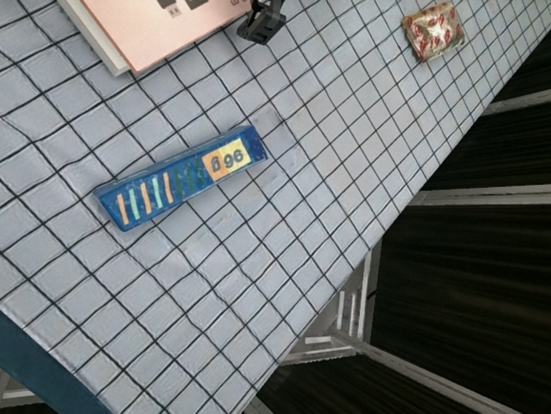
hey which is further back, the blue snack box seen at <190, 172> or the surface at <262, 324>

The surface at <262, 324>.

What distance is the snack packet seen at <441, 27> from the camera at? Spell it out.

Seventy-one centimetres.

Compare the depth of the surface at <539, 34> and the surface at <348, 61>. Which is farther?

The surface at <539, 34>.

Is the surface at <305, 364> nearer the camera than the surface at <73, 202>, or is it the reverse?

The surface at <73, 202>.

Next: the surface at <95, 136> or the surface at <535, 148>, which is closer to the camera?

The surface at <95, 136>.

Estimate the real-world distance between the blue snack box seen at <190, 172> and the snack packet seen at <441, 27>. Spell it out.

Fifty-five centimetres.

